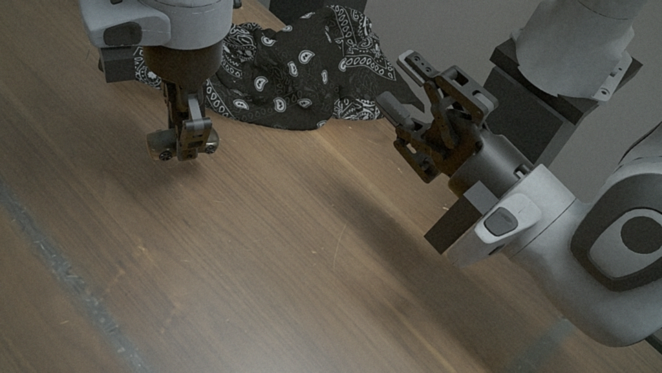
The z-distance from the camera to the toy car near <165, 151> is 70.2 centimetres.
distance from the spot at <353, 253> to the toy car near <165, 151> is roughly 24.3 centimetres
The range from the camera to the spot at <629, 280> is 54.3 centimetres.
